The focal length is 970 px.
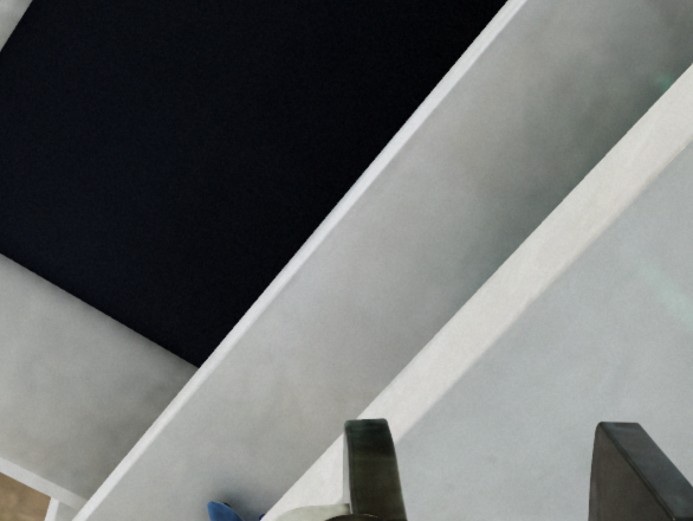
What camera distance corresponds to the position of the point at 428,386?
0.34m

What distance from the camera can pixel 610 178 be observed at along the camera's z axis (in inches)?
12.42

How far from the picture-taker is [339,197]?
81.0 cm

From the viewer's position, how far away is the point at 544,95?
1.627ft

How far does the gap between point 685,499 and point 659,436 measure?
22.0 centimetres

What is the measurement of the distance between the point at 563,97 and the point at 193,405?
27.4cm

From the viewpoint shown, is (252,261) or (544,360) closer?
(544,360)

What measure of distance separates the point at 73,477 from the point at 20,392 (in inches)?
3.09

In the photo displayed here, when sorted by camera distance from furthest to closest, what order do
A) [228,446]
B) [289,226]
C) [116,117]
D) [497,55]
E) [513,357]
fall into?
[289,226]
[116,117]
[228,446]
[497,55]
[513,357]

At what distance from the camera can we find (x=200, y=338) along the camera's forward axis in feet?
2.85

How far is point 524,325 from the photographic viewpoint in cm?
31.6

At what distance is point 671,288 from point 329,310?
0.26 meters

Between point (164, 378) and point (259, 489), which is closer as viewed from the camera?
point (259, 489)

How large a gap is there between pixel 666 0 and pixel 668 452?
0.24 m

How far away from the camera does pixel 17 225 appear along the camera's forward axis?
0.80 metres

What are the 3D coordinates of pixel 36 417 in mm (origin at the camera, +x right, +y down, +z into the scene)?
(-223, 113, 695)

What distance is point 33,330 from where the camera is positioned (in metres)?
0.77

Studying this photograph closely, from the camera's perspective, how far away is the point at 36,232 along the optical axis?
80.9cm

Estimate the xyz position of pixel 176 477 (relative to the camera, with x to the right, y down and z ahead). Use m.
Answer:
(-0.105, 0.134, 0.598)

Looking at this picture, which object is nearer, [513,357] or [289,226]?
[513,357]

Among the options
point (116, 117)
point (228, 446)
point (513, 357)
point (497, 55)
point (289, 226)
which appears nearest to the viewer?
point (513, 357)

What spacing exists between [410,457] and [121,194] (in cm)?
51.7

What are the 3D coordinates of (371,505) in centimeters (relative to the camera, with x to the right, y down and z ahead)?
(0.3, 3.3, 13.1)
